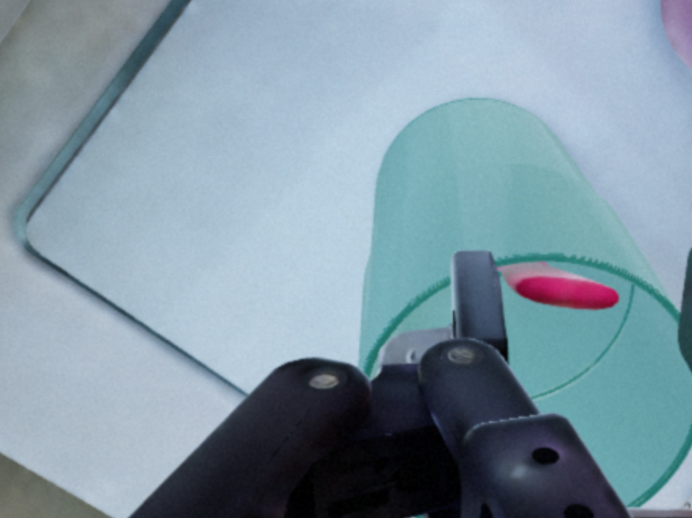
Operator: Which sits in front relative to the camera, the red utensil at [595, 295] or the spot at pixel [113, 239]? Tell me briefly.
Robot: Closer: the red utensil at [595, 295]
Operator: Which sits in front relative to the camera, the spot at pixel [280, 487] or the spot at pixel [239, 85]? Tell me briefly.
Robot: Closer: the spot at pixel [280, 487]
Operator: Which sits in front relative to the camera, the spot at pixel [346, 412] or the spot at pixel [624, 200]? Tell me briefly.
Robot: Closer: the spot at pixel [346, 412]
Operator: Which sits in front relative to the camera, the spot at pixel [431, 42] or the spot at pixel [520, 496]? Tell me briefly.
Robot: Closer: the spot at pixel [520, 496]
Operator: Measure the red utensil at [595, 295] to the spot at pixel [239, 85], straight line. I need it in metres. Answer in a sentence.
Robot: They're about 0.183 m apart.
